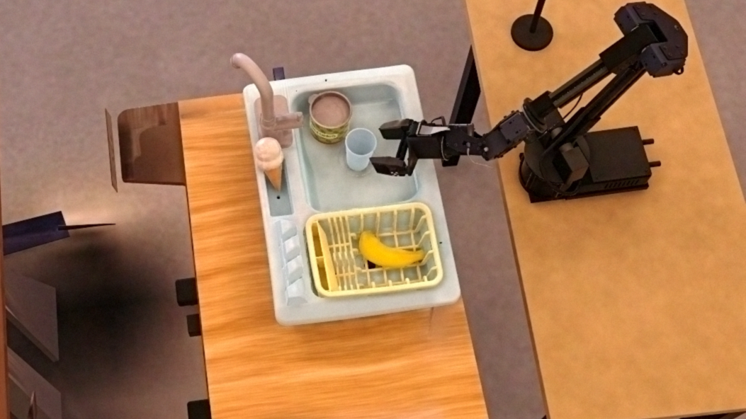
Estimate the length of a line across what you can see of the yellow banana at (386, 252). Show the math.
True span ≈ 8.5 cm
Edge pixels: (359, 242), (413, 262)
Span in the image = √((413 − 359)² + (262 − 242)²) = 58 px
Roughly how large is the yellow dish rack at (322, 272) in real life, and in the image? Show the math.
True span ≈ 18.6 cm
Edge pixels: (309, 258), (437, 243)
Span in the image = √((437 − 309)² + (258 − 243)²) = 129 px
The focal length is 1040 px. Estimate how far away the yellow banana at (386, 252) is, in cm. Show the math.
Distance from the camera = focal length × true span / span in the image = 1040 × 8.5 / 58 = 152.4 cm
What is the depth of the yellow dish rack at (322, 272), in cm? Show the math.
Distance from the camera = focal length × true span / span in the image = 1040 × 18.6 / 129 = 150.0 cm
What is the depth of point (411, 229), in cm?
157.4
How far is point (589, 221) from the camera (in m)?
1.650
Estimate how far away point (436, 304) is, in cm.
148.3
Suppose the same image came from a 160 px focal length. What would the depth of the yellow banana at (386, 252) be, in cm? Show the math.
Distance from the camera = focal length × true span / span in the image = 160 × 8.5 / 58 = 23.4 cm
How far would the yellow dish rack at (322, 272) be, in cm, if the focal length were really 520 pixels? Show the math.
Distance from the camera = focal length × true span / span in the image = 520 × 18.6 / 129 = 75.0 cm
